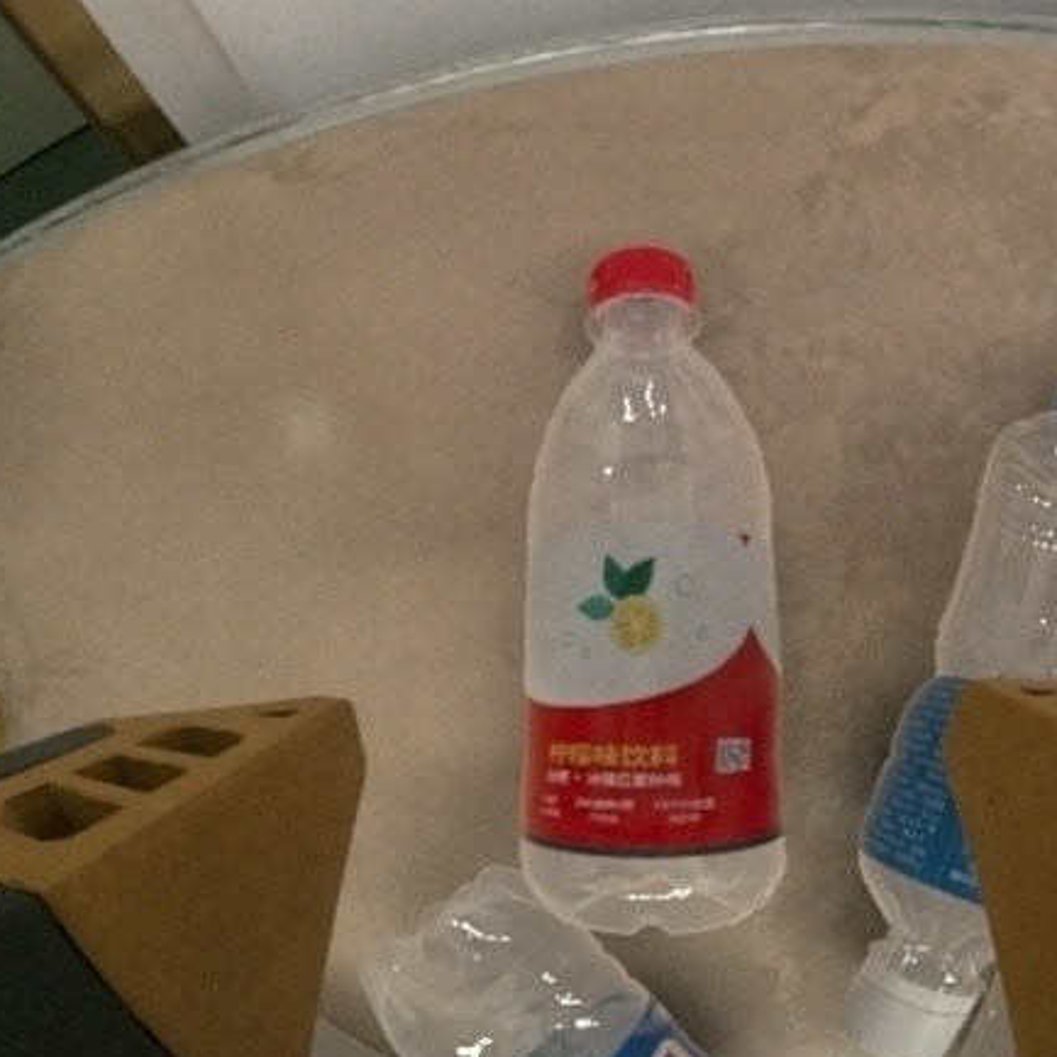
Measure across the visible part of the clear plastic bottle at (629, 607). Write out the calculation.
Real size ≈ 5.6 cm
Endpoints: (525, 607), (775, 607)
Apparent size = 775 − 525 = 250 px
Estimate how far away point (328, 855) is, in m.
0.075
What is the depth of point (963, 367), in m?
0.210
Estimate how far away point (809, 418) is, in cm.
21.1
